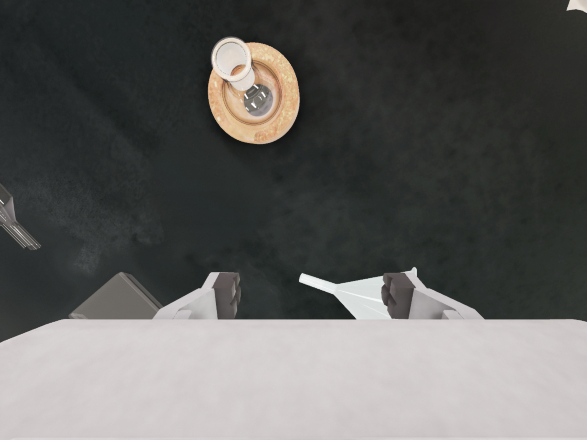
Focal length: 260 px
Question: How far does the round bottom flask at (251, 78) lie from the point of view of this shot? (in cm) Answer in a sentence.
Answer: The round bottom flask at (251, 78) lies at roughly 17.5 cm from the camera.

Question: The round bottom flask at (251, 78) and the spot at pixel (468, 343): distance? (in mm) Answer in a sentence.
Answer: In the real scene, the round bottom flask at (251, 78) and the spot at pixel (468, 343) are separated by 184 mm, point to point.

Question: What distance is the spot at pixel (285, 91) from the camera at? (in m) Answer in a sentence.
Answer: Measured from the camera, the spot at pixel (285, 91) is 0.219 m away.

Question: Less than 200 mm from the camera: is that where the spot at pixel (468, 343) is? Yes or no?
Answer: yes

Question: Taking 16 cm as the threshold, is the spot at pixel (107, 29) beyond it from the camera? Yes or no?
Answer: yes

